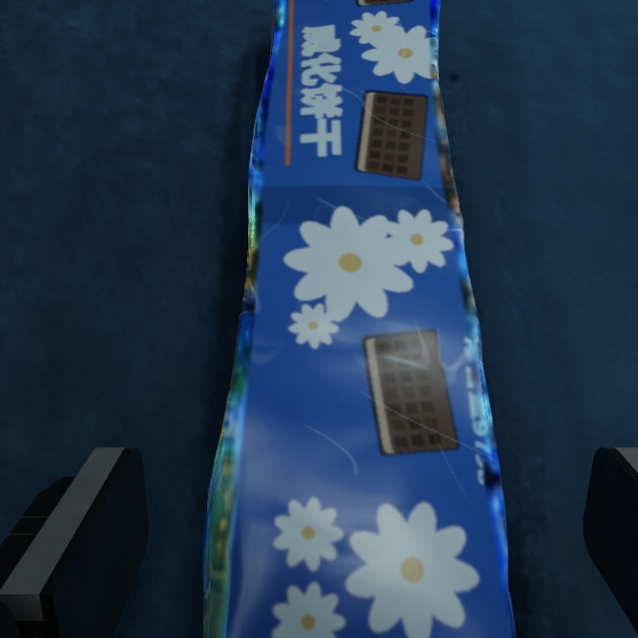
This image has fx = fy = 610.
EE-frame delta to the spot at pixel x=421, y=31: 2 centimeters right, then 9 centimeters up, then 8 centimeters forward.
fingertips to the spot at pixel x=341, y=62: 0 centimeters left, then 8 centimeters up, then 7 centimeters forward.
Wrist-cam up/down from the gripper axis toward the spot at pixel x=272, y=314: Up.
the spot at pixel x=272, y=314 horizontal side vs hand: Left.
